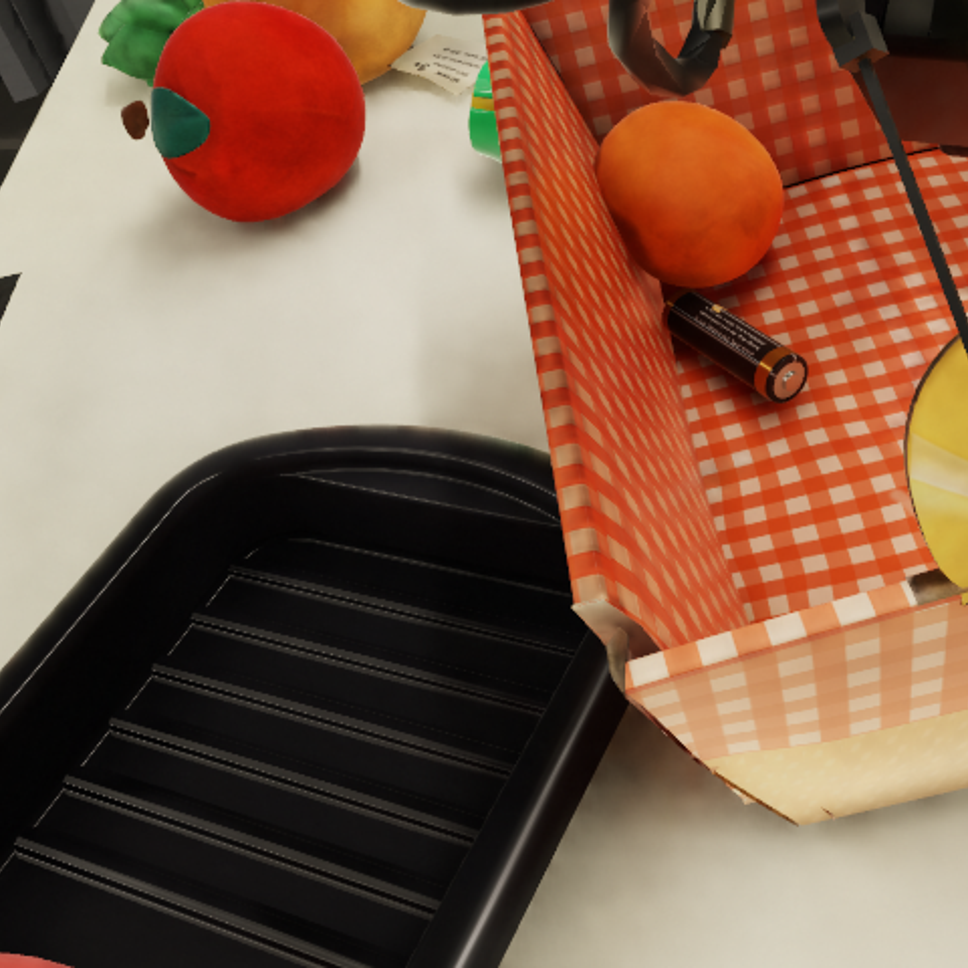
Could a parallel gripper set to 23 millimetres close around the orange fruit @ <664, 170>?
no
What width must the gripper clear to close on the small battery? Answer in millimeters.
Around 14 millimetres, I'd say.
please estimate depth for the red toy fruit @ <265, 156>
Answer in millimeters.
I'd say 480 millimetres.
